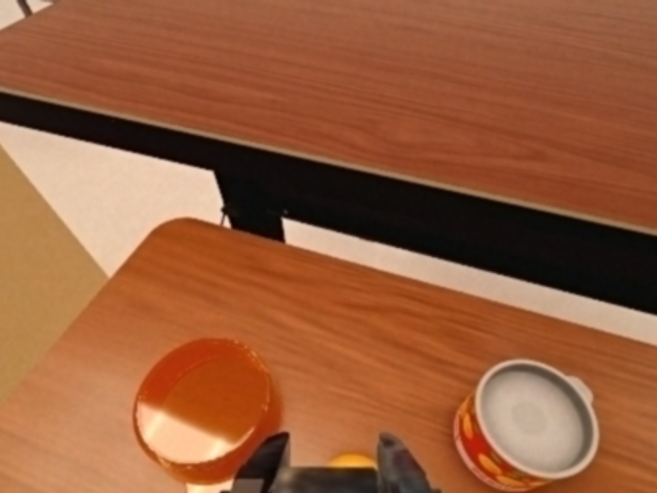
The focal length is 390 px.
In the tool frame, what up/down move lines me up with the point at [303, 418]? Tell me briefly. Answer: Go 0.025 meters down.
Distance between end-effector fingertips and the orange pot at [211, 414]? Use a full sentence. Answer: Measured from the fingertips, the orange pot at [211, 414] is 0.089 meters away.
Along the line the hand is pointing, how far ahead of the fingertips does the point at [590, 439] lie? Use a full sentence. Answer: The forward distance from the fingertips along the gripper's pointing direction to the point at [590, 439] is 0.030 meters.
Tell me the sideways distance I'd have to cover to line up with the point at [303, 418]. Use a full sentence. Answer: The arm's lateral step to align the jaws with the point at [303, 418] is 0.023 meters to the left.
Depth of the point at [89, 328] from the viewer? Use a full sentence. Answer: Relative to the camera, the point at [89, 328] sits at a depth of 0.300 meters.
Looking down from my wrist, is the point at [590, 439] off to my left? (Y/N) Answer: N
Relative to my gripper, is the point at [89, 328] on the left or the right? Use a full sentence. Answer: To bring the tool in line with the point at [89, 328], nudge it left.
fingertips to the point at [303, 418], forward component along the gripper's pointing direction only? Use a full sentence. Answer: The along-axis distance from the fingertips to the point at [303, 418] works out to 0.085 meters.
